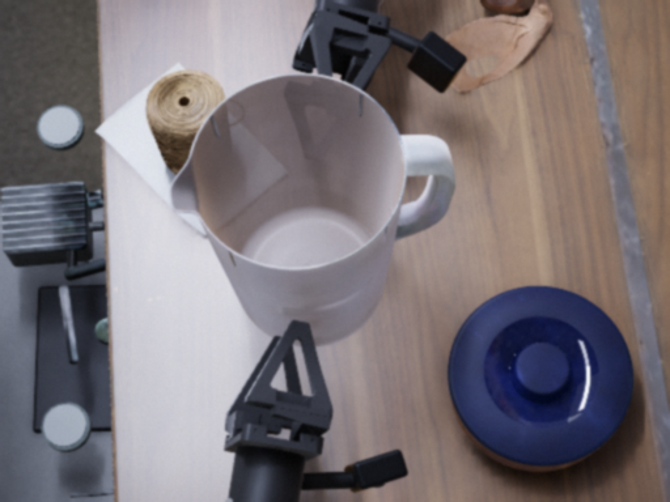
Q: Farther one, point column 98, row 234 or the white pitcher seen at column 258, row 179? Reply in plain English.
A: Point column 98, row 234 is more distant.
Q: Say how far the blue lid seen at column 559, row 377 is from the white pitcher seen at column 258, row 179. Give it in meters. Reply in plain English.
A: Roughly 0.31 meters in a straight line.
Q: Depth of the blue lid seen at column 559, row 377 from the viewer? Give it in meters. Reply in plain English.
A: Approximately 1.38 meters.
